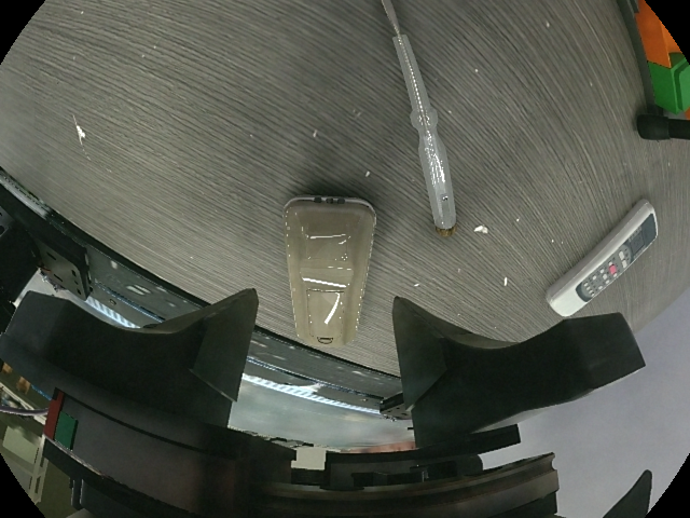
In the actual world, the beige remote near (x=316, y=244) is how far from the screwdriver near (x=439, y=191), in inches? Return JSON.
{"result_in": 2.7}
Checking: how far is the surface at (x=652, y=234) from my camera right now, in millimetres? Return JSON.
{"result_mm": 129}
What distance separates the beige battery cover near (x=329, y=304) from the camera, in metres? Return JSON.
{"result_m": 0.174}
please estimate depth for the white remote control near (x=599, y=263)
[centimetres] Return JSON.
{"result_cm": 15.4}
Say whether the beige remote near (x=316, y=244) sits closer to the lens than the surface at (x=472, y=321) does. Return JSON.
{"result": true}
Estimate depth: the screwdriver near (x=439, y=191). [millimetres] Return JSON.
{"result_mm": 130}
